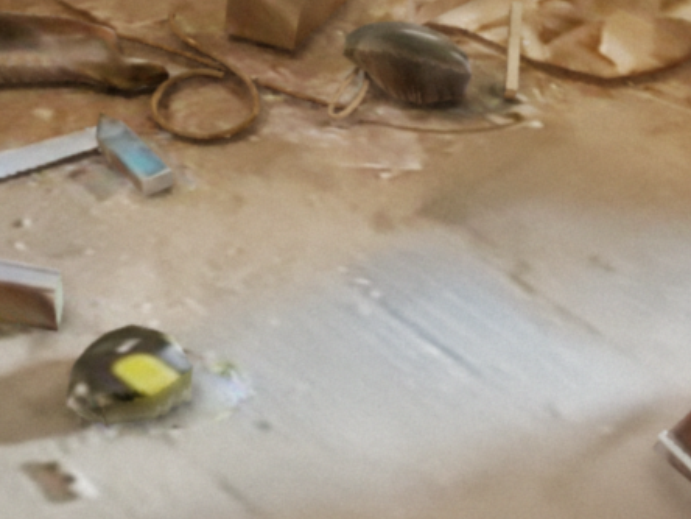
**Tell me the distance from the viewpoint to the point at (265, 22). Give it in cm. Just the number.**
105.9

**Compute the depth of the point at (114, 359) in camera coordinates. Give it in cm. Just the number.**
58.2

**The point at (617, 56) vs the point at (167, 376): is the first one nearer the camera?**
Nope.

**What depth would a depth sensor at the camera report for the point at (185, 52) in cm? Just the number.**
100.8

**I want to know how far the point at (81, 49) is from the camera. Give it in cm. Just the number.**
91.3

